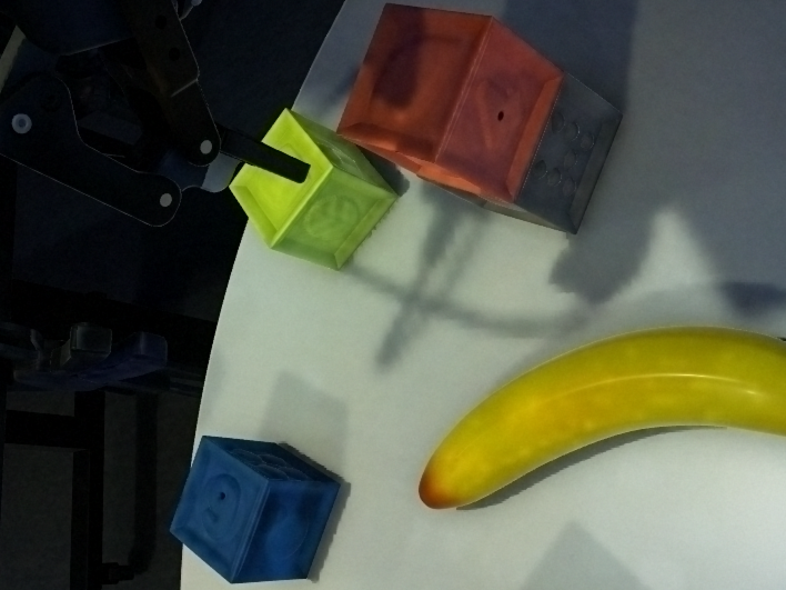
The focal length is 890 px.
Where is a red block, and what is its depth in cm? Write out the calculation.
Position in the image: (490, 103)
Endpoints: (363, 60), (542, 129)
Apparent span = √((542 − 363)² + (129 − 60)²) = 192 px
Real span ≈ 7.5 cm
Distance from the camera = focal length × real span / apparent span = 890 × 7.5 / 192 = 34.8 cm
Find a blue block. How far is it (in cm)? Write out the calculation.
Position in the image: (286, 499)
Endpoints: (184, 488), (320, 537)
Apparent span = √((320 − 184)² + (537 − 488)²) = 145 px
Real span ≈ 7.4 cm
Distance from the camera = focal length × real span / apparent span = 890 × 7.4 / 145 = 45.4 cm
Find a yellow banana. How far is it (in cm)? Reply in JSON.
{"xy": [778, 385], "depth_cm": 29.0}
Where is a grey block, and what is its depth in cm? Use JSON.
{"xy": [582, 113], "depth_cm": 36.7}
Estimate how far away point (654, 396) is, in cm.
31.6
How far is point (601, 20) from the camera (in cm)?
39.7
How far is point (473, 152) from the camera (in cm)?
32.8
